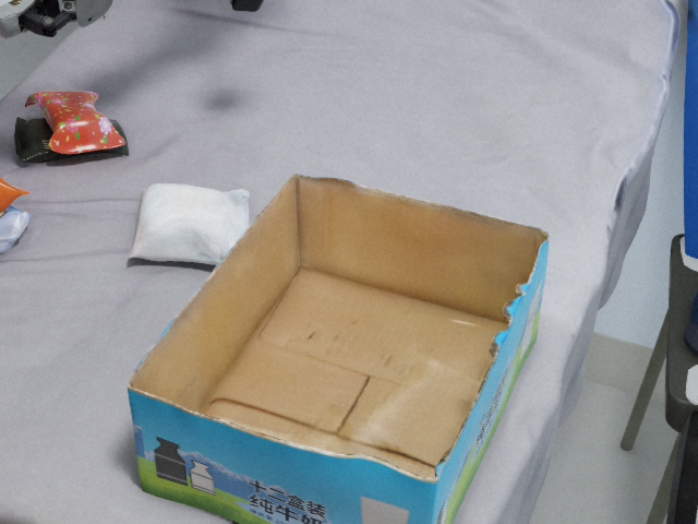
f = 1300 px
Prompt: Does the white pouch at (196, 226) fall at a range of less than 10 ft from the camera?
Response: Yes

Prompt: By what amount is the red floral wipes pack at (67, 116) deeper than point (197, 476)?
Response: 1.3 ft

Prompt: Given point (299, 93) and point (256, 385), return the one closer to the camera.
Response: Point (256, 385)

Prompt: Depth to point (329, 353), please.
Response: 4.0 ft

Prompt: depth of point (377, 441)
Response: 3.7 ft

Prompt: How much farther than point (420, 308) is point (161, 70) from the camera?
Response: 1.2 ft

Prompt: Distance from the white pouch at (196, 226) to the red floral wipes pack at (67, 116)?
Response: 0.8 ft

